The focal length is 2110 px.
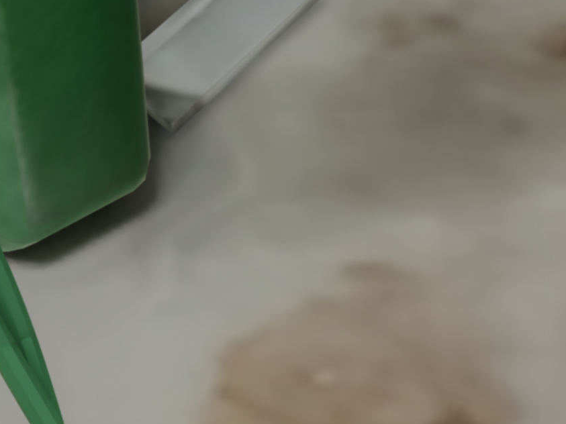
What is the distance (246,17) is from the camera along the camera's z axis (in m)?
0.444

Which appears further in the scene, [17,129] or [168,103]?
[168,103]

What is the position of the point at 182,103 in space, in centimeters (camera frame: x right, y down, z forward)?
(-2.0, -2.2, 42.4)

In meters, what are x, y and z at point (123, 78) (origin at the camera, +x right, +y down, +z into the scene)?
(-0.028, -0.023, 0.368)

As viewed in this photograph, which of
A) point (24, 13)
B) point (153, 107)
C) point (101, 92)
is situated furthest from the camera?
point (153, 107)

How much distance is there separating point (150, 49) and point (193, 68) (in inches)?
0.47

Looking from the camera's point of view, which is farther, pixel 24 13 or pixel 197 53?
pixel 197 53

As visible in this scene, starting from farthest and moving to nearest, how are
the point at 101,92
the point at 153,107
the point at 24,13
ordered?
the point at 153,107
the point at 101,92
the point at 24,13

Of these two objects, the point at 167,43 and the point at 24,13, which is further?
the point at 167,43

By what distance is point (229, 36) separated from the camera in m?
0.440

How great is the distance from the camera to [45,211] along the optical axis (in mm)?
377

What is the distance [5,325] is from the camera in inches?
11.04

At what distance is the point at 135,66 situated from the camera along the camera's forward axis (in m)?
0.370

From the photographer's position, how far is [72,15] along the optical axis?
0.351 meters

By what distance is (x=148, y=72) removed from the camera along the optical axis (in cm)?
43.3

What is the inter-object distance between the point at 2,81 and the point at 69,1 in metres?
0.018

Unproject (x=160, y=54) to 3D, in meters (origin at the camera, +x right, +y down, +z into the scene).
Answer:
(-0.025, -0.033, 0.437)

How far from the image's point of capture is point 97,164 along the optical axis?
37.8 cm

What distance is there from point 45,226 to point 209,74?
0.216 ft

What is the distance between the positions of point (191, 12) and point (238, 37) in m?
0.014

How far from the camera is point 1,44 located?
34.6 centimetres

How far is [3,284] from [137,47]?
9.5 centimetres
